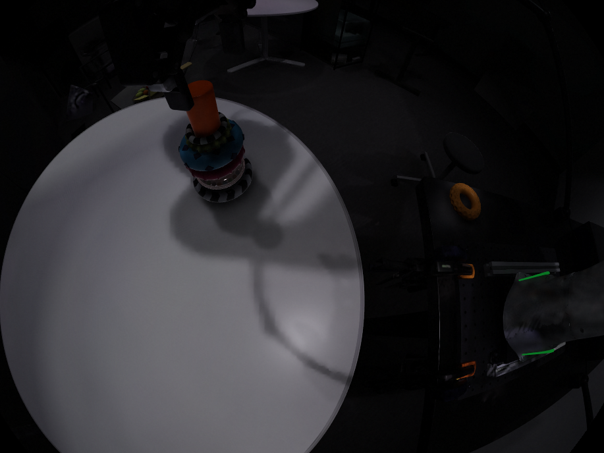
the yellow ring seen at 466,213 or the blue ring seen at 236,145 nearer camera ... the blue ring
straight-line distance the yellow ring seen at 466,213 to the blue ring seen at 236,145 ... 45 centimeters
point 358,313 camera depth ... 34 centimeters
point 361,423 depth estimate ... 108 centimeters
